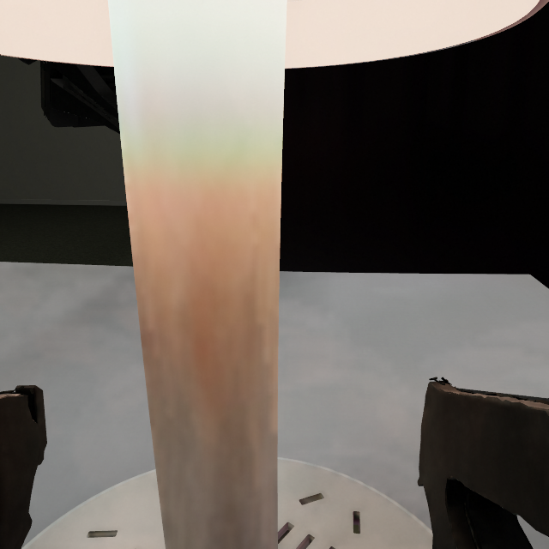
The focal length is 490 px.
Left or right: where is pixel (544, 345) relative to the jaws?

Right

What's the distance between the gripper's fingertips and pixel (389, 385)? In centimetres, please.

19.7 centimeters

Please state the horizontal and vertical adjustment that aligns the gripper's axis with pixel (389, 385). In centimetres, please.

6.5 centimeters right / 7.8 centimeters down

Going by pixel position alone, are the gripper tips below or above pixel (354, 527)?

Above

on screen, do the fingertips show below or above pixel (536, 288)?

Below

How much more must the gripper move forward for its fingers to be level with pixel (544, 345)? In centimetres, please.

21.4 centimeters

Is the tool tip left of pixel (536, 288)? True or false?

True

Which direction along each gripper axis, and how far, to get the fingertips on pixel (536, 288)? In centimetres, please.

21.6 centimeters right / 6.7 centimeters down / 31.6 centimeters forward

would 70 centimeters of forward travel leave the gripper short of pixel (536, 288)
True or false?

False

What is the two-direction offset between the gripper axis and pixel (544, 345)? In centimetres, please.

16.9 centimeters right / 7.4 centimeters down

